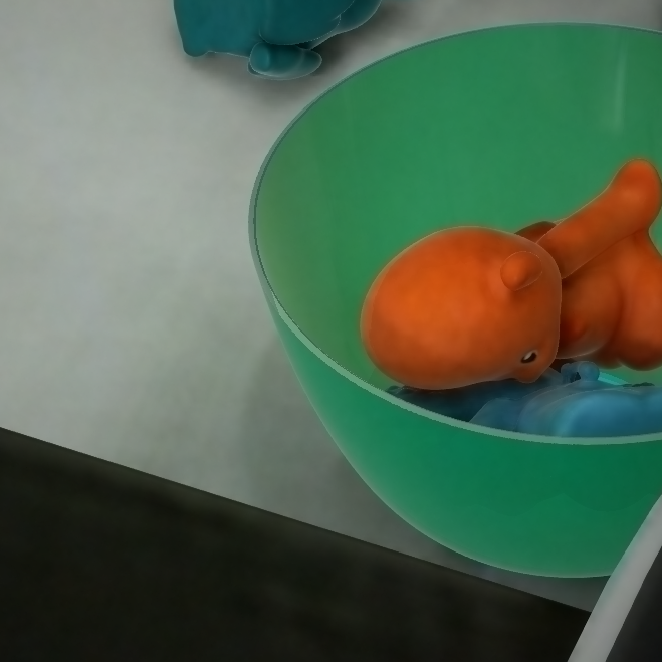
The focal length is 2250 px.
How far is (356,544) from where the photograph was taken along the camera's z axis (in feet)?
1.39

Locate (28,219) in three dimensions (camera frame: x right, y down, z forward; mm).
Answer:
(-89, -33, 662)

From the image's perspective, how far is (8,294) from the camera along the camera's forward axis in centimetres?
63.8

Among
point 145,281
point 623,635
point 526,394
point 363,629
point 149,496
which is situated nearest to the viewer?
point 623,635

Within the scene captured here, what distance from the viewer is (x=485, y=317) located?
0.52 meters

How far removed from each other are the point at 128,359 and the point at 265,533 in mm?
196

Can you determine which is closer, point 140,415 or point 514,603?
point 514,603

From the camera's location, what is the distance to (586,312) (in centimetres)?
55.0

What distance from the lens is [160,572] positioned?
16.62 inches

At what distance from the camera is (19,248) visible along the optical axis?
65.2cm

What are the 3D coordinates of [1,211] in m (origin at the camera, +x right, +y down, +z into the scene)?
(-0.097, -0.035, 0.665)

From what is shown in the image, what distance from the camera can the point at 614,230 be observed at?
1.822 ft

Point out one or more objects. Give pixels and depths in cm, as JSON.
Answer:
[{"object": "orange toy", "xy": [634, 309], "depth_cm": 55.9}]

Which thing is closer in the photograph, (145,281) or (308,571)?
(308,571)

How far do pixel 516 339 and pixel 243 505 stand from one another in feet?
0.37

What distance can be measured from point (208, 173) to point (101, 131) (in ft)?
0.13

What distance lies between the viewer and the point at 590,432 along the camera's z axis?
49.6 cm

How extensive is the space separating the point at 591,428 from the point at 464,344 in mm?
40
